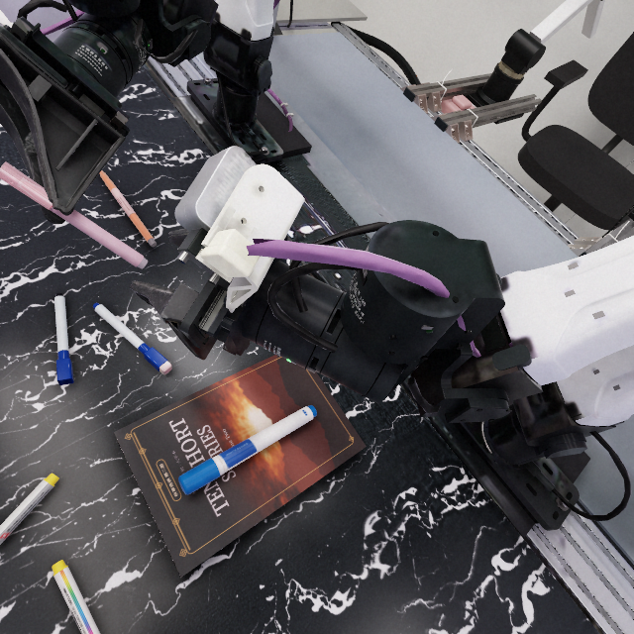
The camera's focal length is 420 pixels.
Relative to the camera, the large blue cap at (203, 475) sits at a depth of 14.5 in.
In the comparison between the blue marker cap at (164, 367) and the white pen at (71, 586), the closer to the camera is the white pen.
Along the camera's viewing axis, the pink cap at (40, 196) is 12.4 in out.
Of the point at (571, 428) and the point at (458, 519), the more remote from the camera is the point at (458, 519).
